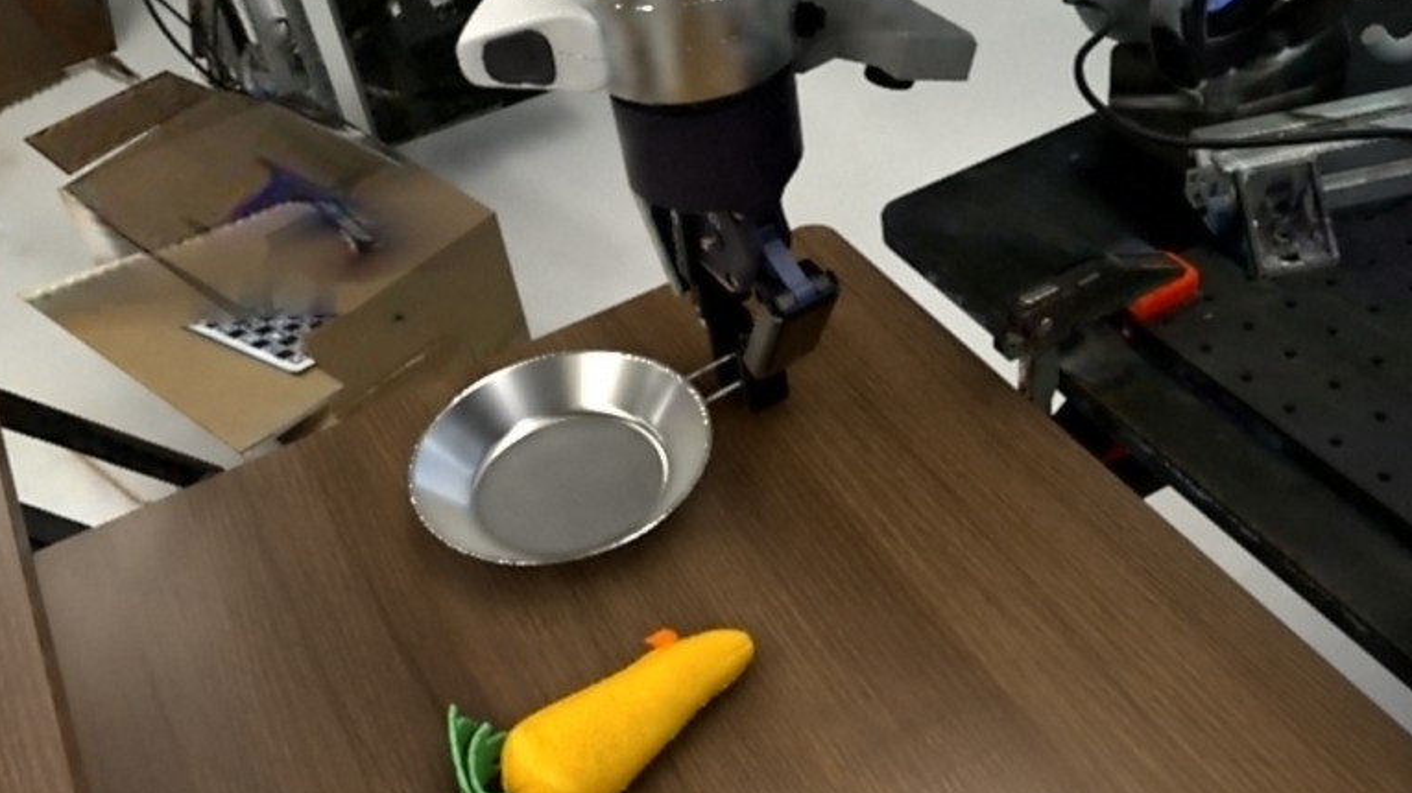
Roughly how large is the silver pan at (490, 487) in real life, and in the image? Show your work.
Real size ~ 13.6 cm
Edges: (413, 456), (708, 456)
Size in the image = 708 - 413 = 295 px
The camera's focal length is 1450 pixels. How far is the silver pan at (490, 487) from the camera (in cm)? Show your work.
Depth = focal length * real size / size in the image = 1450 * 13.6 / 295 = 66.8 cm
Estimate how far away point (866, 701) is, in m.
0.557
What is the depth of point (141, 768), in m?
0.578
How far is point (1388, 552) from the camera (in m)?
0.571
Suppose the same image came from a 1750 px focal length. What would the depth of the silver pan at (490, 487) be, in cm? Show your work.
Depth = focal length * real size / size in the image = 1750 * 13.6 / 295 = 80.7 cm
